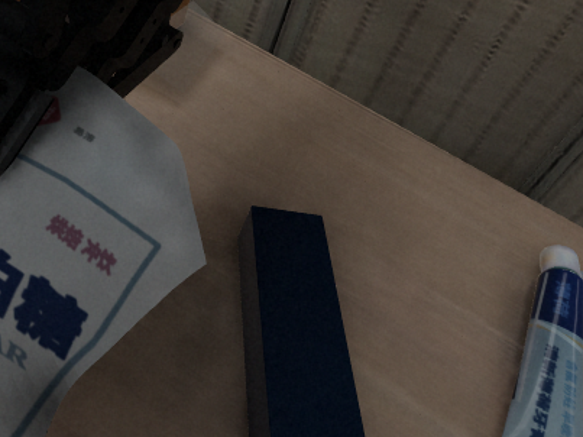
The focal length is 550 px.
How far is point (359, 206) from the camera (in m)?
0.449
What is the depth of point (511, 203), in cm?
50.2
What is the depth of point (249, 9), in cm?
82.6
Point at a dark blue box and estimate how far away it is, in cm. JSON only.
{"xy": [279, 334], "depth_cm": 30.8}
